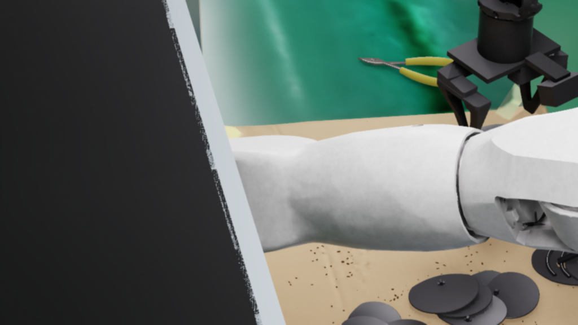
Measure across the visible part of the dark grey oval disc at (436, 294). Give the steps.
Real size ≈ 7.1 cm
Opposite edges: (409, 300), (479, 287)
Size in pixels = sqrt((479 - 409)^2 + (300 - 287)^2) = 71 px
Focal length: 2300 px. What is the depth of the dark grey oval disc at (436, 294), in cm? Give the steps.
Depth = focal length * real size / size in pixels = 2300 * 7.1 / 71 = 230.0 cm
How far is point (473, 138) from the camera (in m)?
1.88
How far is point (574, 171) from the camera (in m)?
1.79
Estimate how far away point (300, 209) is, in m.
1.93
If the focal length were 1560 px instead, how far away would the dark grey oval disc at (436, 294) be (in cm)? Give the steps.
Depth = focal length * real size / size in pixels = 1560 * 7.1 / 71 = 156.0 cm
